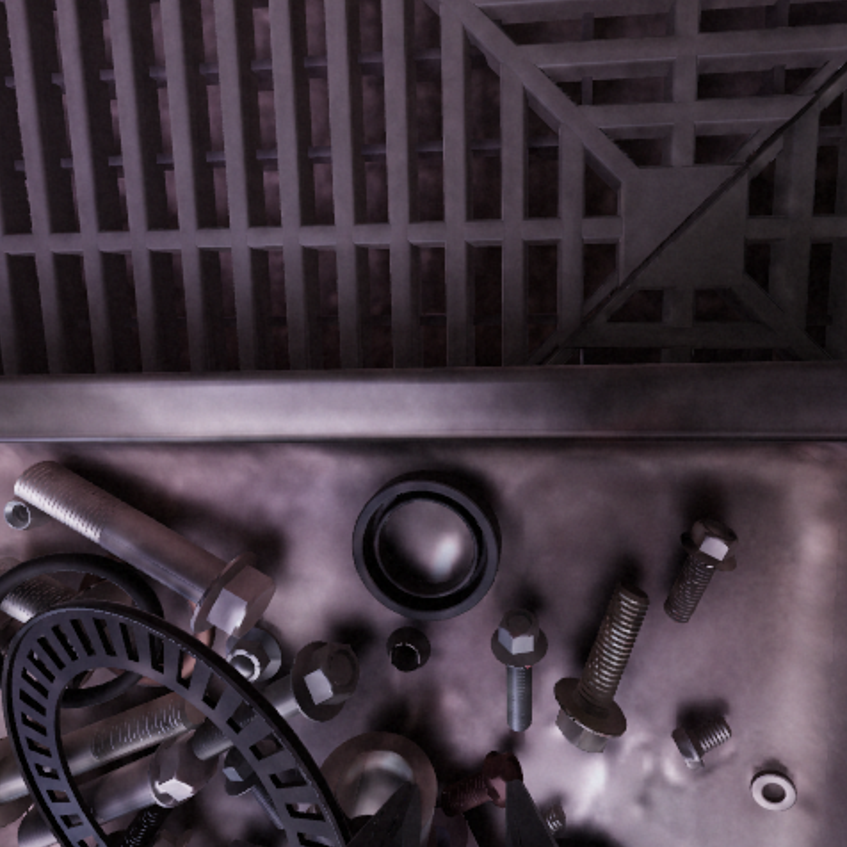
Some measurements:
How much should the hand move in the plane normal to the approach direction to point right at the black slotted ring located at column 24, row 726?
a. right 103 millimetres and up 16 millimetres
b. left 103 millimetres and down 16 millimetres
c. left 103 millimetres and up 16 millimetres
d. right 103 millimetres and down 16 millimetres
b
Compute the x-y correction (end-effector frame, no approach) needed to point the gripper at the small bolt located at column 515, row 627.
Right 11 millimetres and up 11 millimetres.
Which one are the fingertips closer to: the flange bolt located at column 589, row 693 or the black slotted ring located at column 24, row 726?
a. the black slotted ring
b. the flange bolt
b
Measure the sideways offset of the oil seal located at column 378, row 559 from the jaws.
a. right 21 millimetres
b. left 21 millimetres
b
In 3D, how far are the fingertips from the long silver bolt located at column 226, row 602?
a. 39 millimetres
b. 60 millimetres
b
